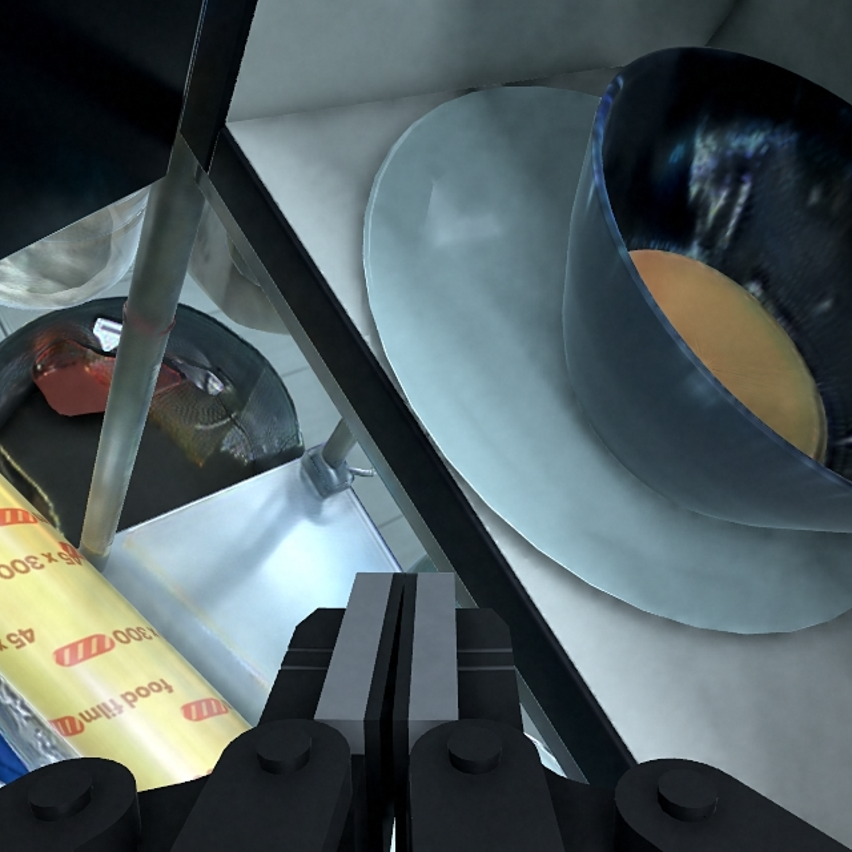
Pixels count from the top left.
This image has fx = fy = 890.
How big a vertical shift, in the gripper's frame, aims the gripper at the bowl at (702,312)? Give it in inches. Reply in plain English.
Looking through the wrist camera, the vertical separation between the gripper's forward line and the bowl is 0.5 in up.
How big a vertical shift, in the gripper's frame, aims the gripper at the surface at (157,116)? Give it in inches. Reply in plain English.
Looking through the wrist camera, the vertical separation between the gripper's forward line and the surface at (157,116) is 3.1 in up.
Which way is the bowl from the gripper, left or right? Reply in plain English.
In the photo, the bowl is found to the right of the gripper.
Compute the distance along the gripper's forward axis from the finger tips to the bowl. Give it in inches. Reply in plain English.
Only counting the approach direction, the bowl is forward of the fingertip plane by 8.6 in.
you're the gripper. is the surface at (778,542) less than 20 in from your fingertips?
yes
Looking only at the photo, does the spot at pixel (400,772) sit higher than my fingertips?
No.
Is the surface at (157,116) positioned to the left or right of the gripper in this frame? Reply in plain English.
Relative to the end effector, the surface at (157,116) falls on the left.
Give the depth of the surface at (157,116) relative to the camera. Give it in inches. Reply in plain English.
The surface at (157,116) is at a depth of 11.1 in.
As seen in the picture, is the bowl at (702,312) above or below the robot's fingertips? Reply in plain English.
In the picture, the bowl at (702,312) is above the robot's fingertips.
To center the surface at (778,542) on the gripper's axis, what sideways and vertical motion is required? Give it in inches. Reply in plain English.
The alignment correction needed for the surface at (778,542) in the end effector's frame is 4.6 in right and 2.4 in down.
